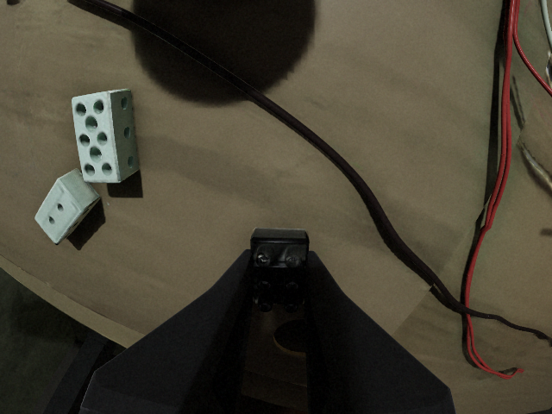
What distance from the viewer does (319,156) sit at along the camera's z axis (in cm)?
11.5

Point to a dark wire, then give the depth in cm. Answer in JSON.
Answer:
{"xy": [276, 107], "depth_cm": 10.4}

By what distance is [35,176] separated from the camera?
0.406 ft

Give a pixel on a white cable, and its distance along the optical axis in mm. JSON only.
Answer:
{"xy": [548, 37], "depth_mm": 76}

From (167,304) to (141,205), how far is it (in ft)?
0.211

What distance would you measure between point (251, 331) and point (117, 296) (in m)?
0.088

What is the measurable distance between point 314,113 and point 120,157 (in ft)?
0.262

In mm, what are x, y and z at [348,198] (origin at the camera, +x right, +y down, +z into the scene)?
(31, -4, 122)

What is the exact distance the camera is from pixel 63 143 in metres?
0.115

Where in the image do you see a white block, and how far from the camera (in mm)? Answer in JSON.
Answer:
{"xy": [77, 199], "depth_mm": 111}

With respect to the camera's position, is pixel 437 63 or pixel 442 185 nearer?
pixel 437 63

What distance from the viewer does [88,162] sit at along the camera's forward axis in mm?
100

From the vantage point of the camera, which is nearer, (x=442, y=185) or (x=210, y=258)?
(x=442, y=185)

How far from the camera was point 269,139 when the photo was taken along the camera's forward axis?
11.3 cm

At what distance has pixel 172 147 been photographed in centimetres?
11.6

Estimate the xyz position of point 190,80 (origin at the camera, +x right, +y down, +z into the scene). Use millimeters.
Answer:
(-34, -51, 103)

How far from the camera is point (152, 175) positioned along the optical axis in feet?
0.398

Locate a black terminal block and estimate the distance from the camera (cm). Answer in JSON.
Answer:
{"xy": [286, 267], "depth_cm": 10.4}

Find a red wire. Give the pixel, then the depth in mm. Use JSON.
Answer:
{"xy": [472, 262], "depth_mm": 127}

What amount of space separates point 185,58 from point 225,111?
0.028 meters

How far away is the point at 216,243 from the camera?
13.5cm
